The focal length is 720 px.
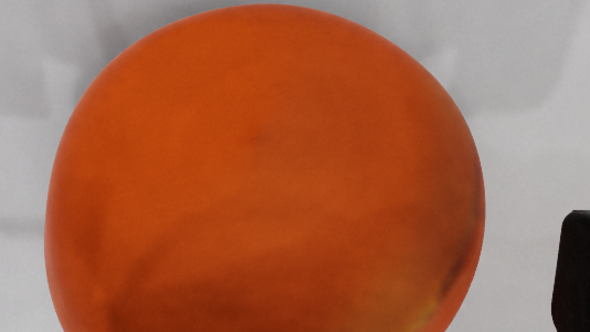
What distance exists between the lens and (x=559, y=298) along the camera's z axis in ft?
0.421

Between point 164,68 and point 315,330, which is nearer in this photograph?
point 315,330

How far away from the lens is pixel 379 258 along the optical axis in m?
0.115

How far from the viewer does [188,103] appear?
129 millimetres

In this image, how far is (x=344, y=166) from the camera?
0.121 m

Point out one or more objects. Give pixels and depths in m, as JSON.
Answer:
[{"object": "orange", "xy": [238, 265], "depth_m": 0.113}]

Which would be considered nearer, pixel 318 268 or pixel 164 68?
pixel 318 268

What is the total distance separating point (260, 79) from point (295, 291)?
40mm

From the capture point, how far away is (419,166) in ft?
0.402

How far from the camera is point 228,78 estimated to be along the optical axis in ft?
0.430

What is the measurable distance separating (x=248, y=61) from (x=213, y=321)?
4.8 cm

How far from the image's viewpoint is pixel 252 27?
137mm

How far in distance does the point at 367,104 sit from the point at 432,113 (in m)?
0.012

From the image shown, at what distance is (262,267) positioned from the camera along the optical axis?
113 mm

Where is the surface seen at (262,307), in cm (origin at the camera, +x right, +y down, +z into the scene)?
(-0.5, 2.1, 11.1)

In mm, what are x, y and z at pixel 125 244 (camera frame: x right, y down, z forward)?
(-28, 13, 117)
